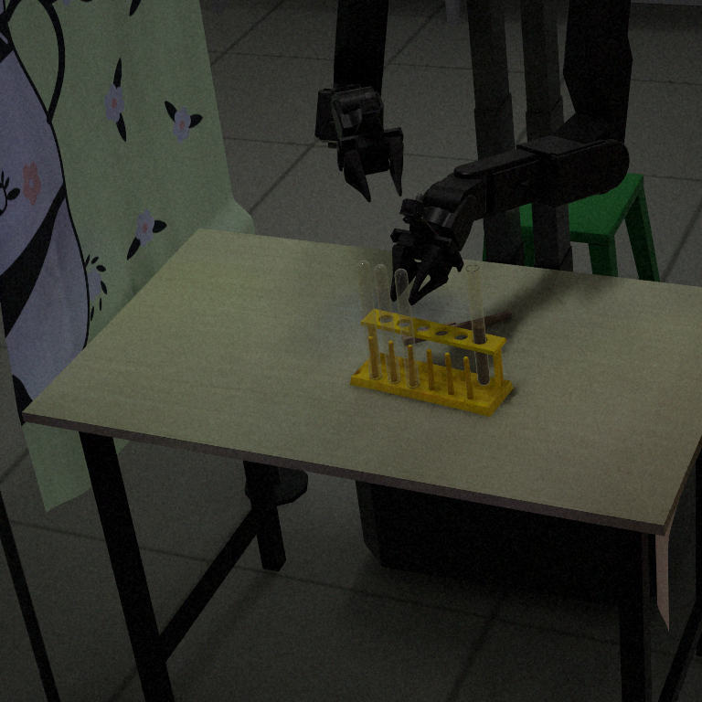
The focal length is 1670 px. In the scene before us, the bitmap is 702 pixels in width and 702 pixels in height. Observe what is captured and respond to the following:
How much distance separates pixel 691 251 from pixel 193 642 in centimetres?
173.8

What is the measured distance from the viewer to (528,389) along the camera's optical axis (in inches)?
98.95

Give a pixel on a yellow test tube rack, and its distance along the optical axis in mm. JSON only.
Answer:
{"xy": [445, 386], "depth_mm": 2519}

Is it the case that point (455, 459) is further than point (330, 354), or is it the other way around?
point (330, 354)

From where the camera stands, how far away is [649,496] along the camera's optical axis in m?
2.27

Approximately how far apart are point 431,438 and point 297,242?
2.174 ft

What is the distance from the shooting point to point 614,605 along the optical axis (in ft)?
10.15

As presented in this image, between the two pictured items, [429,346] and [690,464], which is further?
[429,346]

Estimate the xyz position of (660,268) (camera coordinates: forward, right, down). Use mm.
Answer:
(4172, 771, -206)

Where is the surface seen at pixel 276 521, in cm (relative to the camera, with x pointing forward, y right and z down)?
(331.7, -14.8, 33.8)

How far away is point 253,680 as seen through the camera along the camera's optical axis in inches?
122.25

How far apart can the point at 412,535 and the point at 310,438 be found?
76.9 cm

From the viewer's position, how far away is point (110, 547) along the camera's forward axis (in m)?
2.79

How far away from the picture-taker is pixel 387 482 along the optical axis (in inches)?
93.70

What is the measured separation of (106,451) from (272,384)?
303 mm

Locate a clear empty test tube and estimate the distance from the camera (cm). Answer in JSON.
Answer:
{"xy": [408, 346], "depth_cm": 248.4}

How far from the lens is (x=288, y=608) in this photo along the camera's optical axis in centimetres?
326.3

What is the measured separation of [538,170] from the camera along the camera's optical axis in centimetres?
260.4
